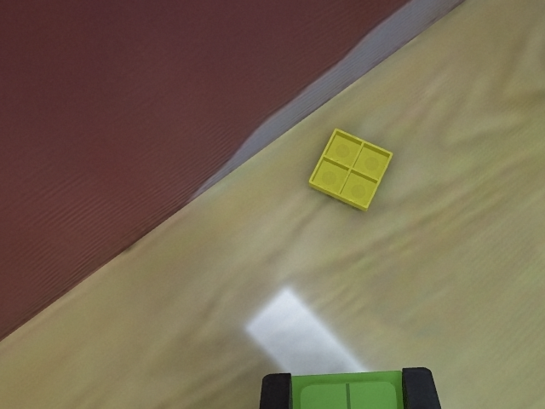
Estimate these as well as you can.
1. Does the direction the gripper faces take it within 30 mm of the yellow square plate near <340, 161>?
yes
2. What is the remaining forward travel for the fingers to reach the yellow square plate near <340, 161>?
Moving straight along its axis, the tool tip reaches the level of the yellow square plate near <340, 161> after 158 mm.
